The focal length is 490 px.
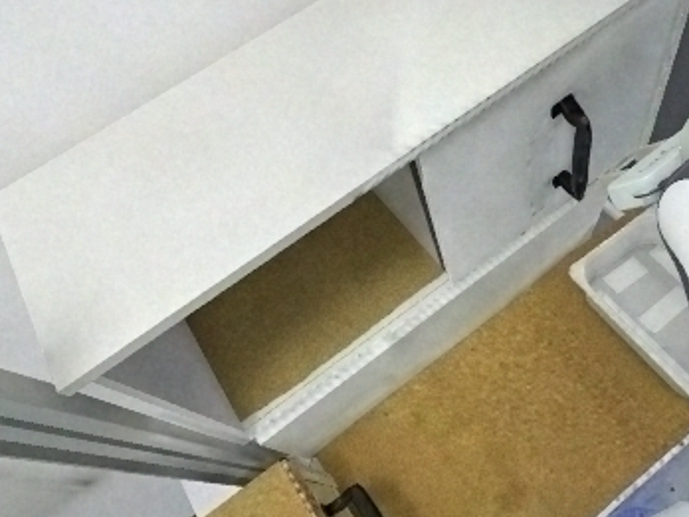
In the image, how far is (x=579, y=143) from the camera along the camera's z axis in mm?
715

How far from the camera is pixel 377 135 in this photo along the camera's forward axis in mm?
651

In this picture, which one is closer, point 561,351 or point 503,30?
point 503,30

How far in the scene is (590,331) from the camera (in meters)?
1.014

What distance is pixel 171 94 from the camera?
81.8 centimetres

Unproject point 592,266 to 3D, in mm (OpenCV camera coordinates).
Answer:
(575, 14, 1040)

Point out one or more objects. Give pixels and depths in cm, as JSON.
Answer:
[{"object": "sliding cabinet door", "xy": [482, 179], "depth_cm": 74.9}]

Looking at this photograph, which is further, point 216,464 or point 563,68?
point 216,464

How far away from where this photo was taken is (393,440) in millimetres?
1059

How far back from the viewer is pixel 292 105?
2.388ft

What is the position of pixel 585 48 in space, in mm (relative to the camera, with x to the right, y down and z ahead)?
(341, -295, 664)

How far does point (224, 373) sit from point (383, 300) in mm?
333

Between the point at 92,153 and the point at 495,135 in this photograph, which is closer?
the point at 495,135

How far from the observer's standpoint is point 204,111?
0.775 meters

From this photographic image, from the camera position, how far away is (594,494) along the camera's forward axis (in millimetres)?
856

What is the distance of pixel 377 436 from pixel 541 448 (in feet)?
1.190

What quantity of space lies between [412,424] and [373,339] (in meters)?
0.269

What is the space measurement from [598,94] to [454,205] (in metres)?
0.299
